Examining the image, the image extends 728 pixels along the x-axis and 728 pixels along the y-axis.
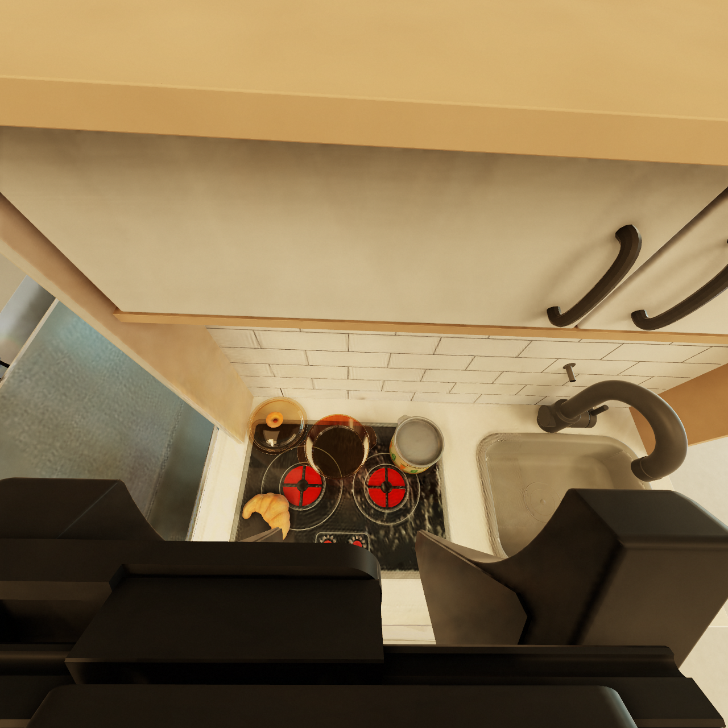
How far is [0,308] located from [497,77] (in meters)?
0.510

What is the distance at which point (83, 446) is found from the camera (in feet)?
1.347

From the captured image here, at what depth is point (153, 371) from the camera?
0.825 ft

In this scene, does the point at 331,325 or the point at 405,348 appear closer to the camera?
the point at 331,325

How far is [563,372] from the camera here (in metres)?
0.402

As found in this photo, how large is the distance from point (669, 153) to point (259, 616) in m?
0.113

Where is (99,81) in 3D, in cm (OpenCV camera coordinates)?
(-5.1, -5.4, 6.0)

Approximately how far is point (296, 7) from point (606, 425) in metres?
0.599

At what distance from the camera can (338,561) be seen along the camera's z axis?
37 mm

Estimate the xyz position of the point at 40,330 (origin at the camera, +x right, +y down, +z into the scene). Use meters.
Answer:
(-0.367, -0.038, 0.358)

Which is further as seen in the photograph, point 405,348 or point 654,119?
point 405,348

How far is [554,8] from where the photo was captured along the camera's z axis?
9.2 centimetres

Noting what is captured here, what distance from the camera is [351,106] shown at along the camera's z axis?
0.207ft

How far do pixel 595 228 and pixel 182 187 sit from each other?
177 millimetres

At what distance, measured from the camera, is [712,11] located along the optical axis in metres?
0.097

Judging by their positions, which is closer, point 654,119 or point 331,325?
point 654,119

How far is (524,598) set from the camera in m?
0.063
